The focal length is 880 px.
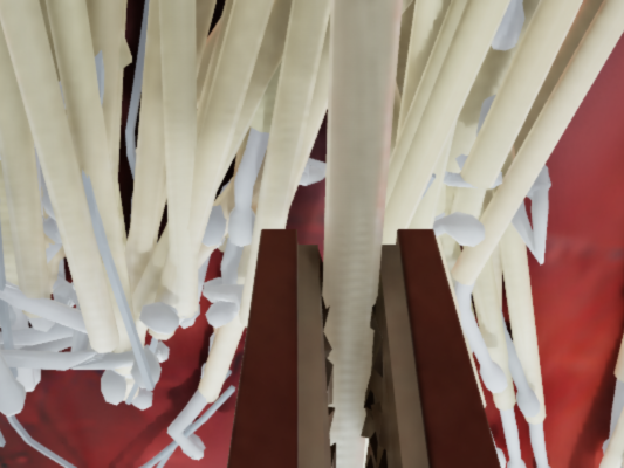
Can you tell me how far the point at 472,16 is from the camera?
0.112 metres

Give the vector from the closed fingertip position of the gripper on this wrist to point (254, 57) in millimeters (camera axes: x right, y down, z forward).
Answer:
(-11, -33, 28)

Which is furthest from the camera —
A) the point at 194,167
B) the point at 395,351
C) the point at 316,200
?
the point at 316,200

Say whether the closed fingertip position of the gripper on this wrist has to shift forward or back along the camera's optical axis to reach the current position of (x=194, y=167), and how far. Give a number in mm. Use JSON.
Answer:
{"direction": "forward", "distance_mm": 42}

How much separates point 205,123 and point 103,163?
0.62 inches

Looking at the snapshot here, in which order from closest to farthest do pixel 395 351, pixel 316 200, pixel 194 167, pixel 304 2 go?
pixel 395 351
pixel 304 2
pixel 194 167
pixel 316 200

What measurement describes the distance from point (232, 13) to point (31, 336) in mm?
83

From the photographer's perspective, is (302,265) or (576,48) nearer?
(302,265)

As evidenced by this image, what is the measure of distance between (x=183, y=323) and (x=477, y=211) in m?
0.064

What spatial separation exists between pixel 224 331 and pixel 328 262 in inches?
4.18

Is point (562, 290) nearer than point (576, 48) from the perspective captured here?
No

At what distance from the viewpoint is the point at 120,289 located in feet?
0.460

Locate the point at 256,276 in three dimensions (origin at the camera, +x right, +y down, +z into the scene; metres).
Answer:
(-0.005, 0.004, 0.080)

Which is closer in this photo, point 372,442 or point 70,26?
point 372,442

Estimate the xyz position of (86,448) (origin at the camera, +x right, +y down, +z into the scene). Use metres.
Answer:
(-0.057, 0.054, 0.223)

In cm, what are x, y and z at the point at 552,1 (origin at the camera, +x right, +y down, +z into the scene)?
(3.1, -3.0, 11.4)

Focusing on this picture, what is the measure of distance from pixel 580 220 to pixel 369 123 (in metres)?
0.123

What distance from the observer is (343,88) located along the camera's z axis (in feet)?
0.213

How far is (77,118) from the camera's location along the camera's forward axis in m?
0.121

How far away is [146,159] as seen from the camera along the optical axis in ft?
0.455

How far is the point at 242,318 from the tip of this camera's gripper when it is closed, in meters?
0.068

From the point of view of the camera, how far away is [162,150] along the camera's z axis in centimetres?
13.8

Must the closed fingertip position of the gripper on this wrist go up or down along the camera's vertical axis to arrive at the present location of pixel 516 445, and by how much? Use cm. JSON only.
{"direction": "down", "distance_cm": 4.2}

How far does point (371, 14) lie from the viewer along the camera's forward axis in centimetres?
6.1

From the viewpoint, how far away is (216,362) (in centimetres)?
18.9

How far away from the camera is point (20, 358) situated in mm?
146
